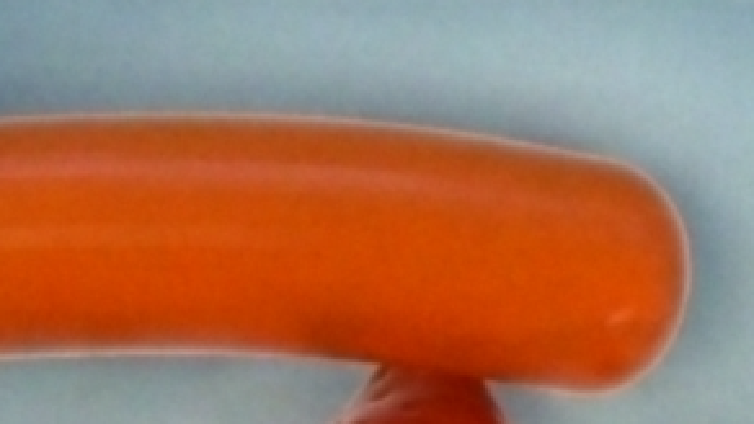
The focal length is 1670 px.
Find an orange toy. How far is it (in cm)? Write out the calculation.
Position in the image: (548, 301)
Opposite edges: (195, 353), (201, 114)
Size in the image = sqrt((201 - 195)^2 + (353 - 114)^2) = 239 px
True size: about 2.7 cm
Distance from the camera = focal length * true size / size in the image = 1670 * 2.7 / 239 = 18.9 cm
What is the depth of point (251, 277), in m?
0.179
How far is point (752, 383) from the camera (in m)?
0.213
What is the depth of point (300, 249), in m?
0.179
